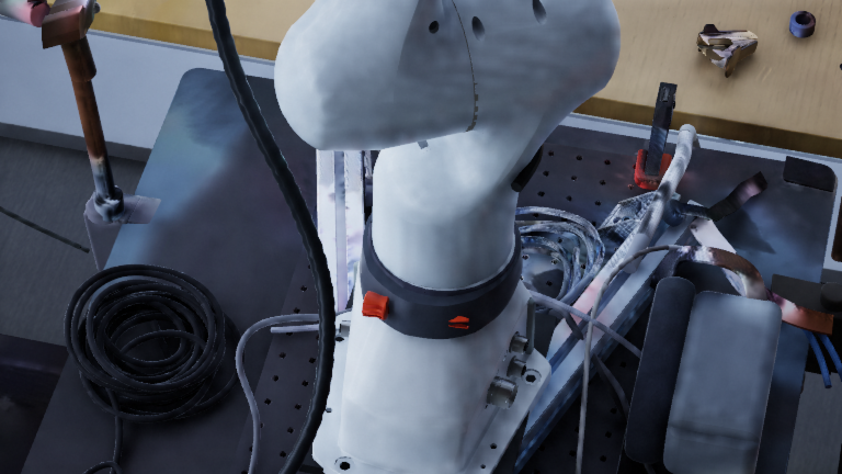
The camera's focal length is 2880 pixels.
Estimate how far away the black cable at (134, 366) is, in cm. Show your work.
Physical span ≈ 11.9 cm
Edges: (80, 374), (223, 355)
Apparent span = √((223 - 80)² + (374 - 355)²) = 144 px
Depth = focal length × physical span / apparent span = 2880 × 11.9 / 144 = 238.0 cm
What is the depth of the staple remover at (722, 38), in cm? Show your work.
Physical span ≈ 4.6 cm
Edges: (707, 24), (743, 58)
Apparent span = √((743 - 707)² + (58 - 24)²) = 50 px
Depth = focal length × physical span / apparent span = 2880 × 4.6 / 50 = 265.0 cm
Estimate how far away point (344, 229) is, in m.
2.458
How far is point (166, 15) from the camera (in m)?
2.702
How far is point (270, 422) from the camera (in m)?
2.350
